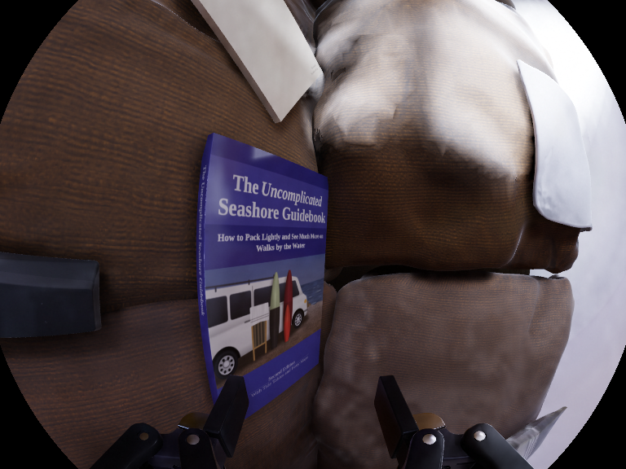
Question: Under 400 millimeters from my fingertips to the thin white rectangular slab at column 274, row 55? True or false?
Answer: True.

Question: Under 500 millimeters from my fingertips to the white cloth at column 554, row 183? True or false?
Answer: True.

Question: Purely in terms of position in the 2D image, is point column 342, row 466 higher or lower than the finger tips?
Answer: Lower.

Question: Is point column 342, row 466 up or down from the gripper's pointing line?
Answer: Down.

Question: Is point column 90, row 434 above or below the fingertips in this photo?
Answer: Below.

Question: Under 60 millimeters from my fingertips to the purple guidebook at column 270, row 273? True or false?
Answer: False.

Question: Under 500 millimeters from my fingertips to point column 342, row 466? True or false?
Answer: True.

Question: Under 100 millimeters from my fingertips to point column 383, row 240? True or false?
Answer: False.

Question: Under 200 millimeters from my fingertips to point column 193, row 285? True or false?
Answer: True.

